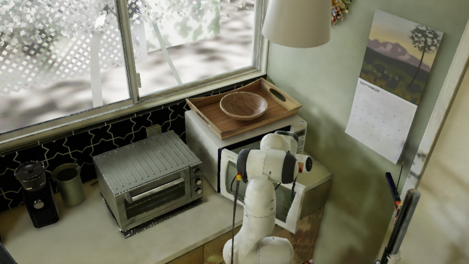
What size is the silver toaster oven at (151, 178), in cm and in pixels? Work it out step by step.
Actual span: about 49.2 cm
Edge pixels: (103, 200), (197, 157)
Apparent span = sqrt((197 - 103)^2 + (200 - 157)^2) = 103 px
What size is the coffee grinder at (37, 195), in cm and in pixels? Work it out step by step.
Actual span: about 30.5 cm
Edge pixels: (26, 161), (48, 225)
Apparent span = sqrt((48 - 26)^2 + (225 - 161)^2) = 68 px
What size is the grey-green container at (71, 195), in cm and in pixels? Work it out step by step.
Actual span: about 21.2 cm
Edge pixels: (62, 164), (80, 204)
Apparent span = sqrt((80 - 62)^2 + (204 - 164)^2) = 44 px
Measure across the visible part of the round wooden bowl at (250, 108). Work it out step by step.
Actual span: about 24.9 cm
Edge pixels: (219, 106), (268, 106)
Apparent span = 268 - 219 = 49 px
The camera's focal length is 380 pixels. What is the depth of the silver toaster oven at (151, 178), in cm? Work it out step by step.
Distance = focal length * actual span / apparent span = 380 * 49.2 / 103 = 181.5 cm
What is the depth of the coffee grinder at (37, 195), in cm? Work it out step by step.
Distance = focal length * actual span / apparent span = 380 * 30.5 / 68 = 170.4 cm
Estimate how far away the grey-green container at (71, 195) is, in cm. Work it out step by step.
Distance = focal length * actual span / apparent span = 380 * 21.2 / 44 = 183.1 cm
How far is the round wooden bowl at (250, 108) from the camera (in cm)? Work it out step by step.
Distance = focal length * actual span / apparent span = 380 * 24.9 / 49 = 193.1 cm
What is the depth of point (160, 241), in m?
1.694
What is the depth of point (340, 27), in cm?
174.8
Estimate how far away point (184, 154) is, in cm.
179.6
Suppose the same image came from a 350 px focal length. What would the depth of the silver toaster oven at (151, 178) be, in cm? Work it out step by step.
Distance = focal length * actual span / apparent span = 350 * 49.2 / 103 = 167.2 cm
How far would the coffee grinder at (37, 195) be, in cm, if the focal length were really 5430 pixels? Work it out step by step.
Distance = focal length * actual span / apparent span = 5430 * 30.5 / 68 = 2435.5 cm
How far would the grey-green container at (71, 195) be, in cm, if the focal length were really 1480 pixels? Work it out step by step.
Distance = focal length * actual span / apparent span = 1480 * 21.2 / 44 = 713.1 cm
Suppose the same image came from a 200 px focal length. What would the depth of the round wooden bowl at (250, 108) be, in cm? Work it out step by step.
Distance = focal length * actual span / apparent span = 200 * 24.9 / 49 = 101.6 cm
